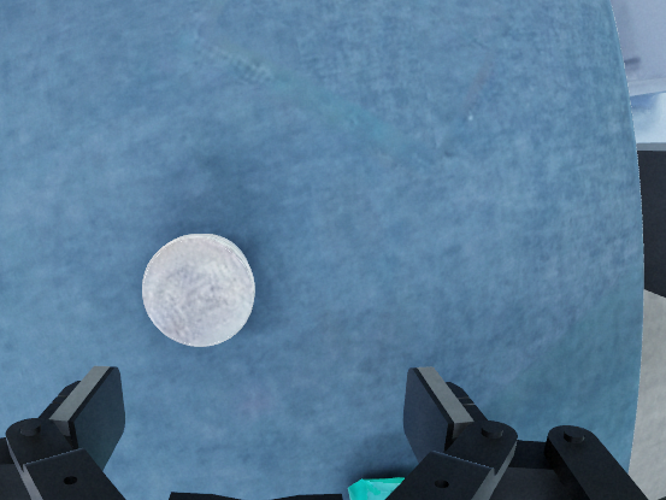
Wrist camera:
Relative to my fingers, pixel (320,123) is on my right.
Taken left-right from the claw, pixel (174,271) is located 46mm left.
The forward offset of pixel (174,271) from the gripper's fingertips along the tool axis is 97mm.
To line the gripper up with pixel (258,311), it needs to move 6mm left.
The fingertips would draw level with pixel (258,311) after a forward move of 134mm.
From the hand camera's perspective, pixel (320,123) is offset from the gripper centerline by 90mm up.
